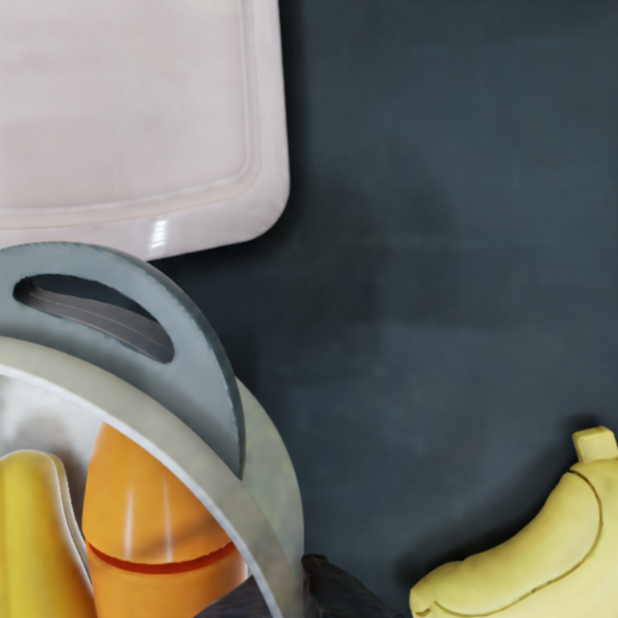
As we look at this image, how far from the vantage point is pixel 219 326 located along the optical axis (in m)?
0.18

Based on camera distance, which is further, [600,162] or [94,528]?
[600,162]

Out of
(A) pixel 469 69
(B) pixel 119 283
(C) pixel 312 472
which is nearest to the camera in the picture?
(B) pixel 119 283

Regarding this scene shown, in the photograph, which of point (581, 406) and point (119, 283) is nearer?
point (119, 283)

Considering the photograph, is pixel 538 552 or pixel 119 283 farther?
pixel 538 552

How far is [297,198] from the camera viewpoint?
164mm

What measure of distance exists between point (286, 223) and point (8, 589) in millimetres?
119

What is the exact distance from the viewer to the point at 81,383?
75 millimetres

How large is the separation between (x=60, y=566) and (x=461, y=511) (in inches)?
5.11

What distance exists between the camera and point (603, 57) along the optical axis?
0.14 metres

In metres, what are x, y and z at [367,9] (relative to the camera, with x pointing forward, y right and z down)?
(0.149, 0.017, -0.088)

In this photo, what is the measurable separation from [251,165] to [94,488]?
0.10m

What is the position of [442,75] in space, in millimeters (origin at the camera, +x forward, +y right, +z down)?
(150, 39, -69)

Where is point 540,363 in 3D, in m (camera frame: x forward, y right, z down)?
(0.165, 0.075, 0.018)

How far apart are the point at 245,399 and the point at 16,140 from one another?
127 millimetres

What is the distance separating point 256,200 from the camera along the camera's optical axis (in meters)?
0.15

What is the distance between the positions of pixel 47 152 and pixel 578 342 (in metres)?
0.18

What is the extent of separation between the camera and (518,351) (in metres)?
0.17

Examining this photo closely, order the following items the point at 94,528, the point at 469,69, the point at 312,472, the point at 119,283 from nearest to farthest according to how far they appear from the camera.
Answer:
the point at 119,283 → the point at 94,528 → the point at 469,69 → the point at 312,472

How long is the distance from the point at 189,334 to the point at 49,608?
74 mm

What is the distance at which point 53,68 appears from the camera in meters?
0.16

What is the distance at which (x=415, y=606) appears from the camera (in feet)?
0.56

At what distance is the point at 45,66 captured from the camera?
16.3 cm
